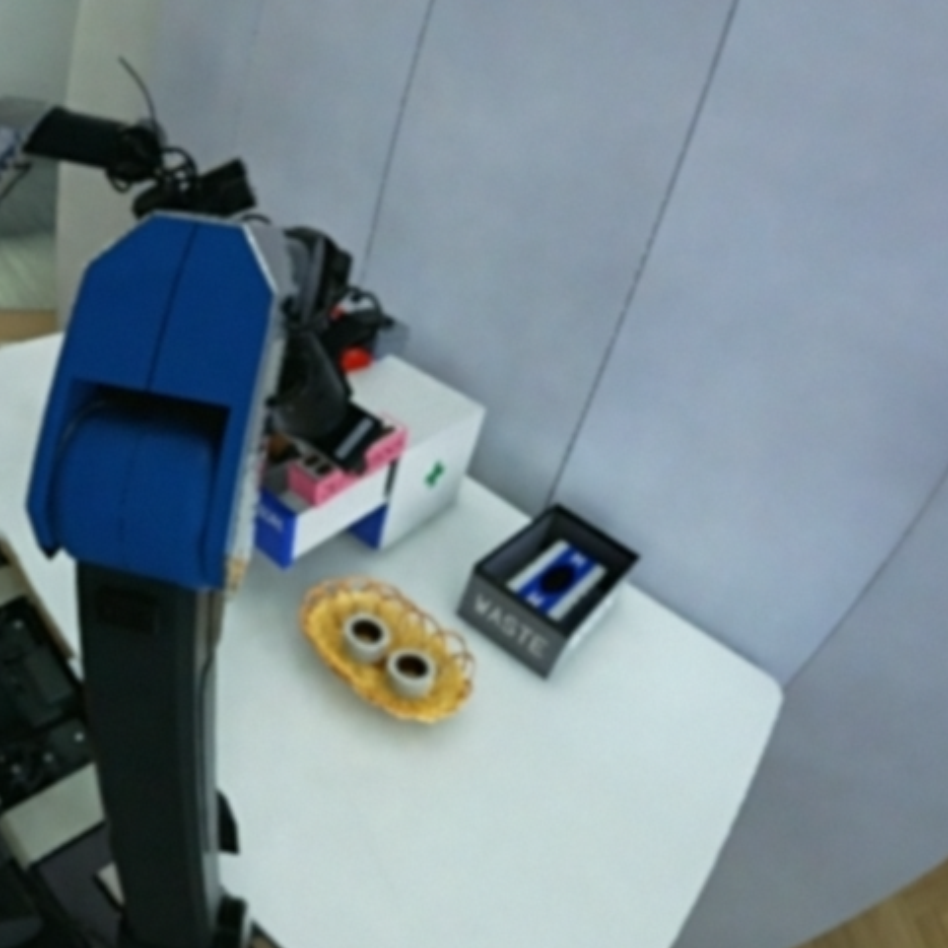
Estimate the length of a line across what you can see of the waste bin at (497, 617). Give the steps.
True size ~ 14.3 cm
Edges: (496, 546), (598, 622)
Size in the image = sqrt((598 - 496)**2 + (622 - 546)**2) = 127 px
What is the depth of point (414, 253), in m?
0.86
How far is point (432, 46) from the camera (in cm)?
73.7
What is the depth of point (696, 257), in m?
0.64
